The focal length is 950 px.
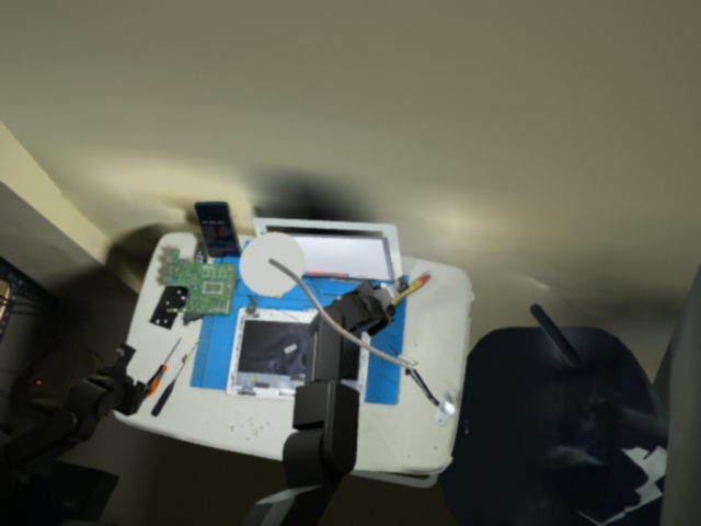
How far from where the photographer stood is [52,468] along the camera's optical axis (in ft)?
8.959

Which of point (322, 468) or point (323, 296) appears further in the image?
point (323, 296)

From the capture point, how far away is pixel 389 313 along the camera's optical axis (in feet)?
6.355

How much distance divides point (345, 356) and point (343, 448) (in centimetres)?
36.2

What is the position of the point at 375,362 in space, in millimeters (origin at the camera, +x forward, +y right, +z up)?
(2034, 53, -212)

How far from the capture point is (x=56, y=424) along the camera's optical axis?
1.811 m

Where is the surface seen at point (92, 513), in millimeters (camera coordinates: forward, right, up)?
(2719, -737, -715)

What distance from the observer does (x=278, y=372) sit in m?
2.062

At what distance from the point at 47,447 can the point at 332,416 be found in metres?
0.559

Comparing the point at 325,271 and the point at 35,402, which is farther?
the point at 35,402

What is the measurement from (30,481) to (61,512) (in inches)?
5.46

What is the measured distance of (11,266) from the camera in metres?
2.760

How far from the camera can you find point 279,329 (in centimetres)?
209.6

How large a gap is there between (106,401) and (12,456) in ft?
0.657

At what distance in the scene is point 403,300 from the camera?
6.797 ft

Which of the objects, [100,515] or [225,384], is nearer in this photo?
[225,384]

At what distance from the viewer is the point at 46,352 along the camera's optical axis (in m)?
2.895
